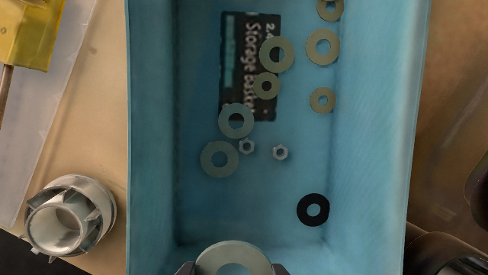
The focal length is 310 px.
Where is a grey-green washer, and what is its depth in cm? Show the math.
Position in the image: (242, 108)
Edge pixels: (218, 121), (253, 121)
Apparent span = 253 - 218 = 35 px
Physical span ≈ 2.3 cm
Distance from the camera = focal length · physical span / apparent span = 310 · 2.3 / 35 = 20.4 cm
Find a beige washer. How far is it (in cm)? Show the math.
Position in the image: (288, 54)
Edge pixels: (276, 36), (276, 72)
Apparent span = 72 - 36 = 36 px
Physical span ≈ 2.3 cm
Distance from the camera = focal length · physical span / apparent span = 310 · 2.3 / 36 = 19.8 cm
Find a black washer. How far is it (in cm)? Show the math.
Position in the image: (306, 199)
Edge pixels: (296, 210), (329, 210)
Apparent span = 329 - 296 = 33 px
Physical span ≈ 2.3 cm
Distance from the camera = focal length · physical span / apparent span = 310 · 2.3 / 33 = 21.6 cm
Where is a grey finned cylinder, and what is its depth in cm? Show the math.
Position in the image: (63, 214)
Edge pixels: (41, 190), (94, 245)
Apparent span = √((94 - 41)² + (245 - 190)²) = 76 px
Physical span ≈ 4.7 cm
Distance from the camera = focal length · physical span / apparent span = 310 · 4.7 / 76 = 19.2 cm
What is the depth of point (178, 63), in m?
0.19
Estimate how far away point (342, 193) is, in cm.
19.6
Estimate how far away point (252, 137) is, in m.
0.20
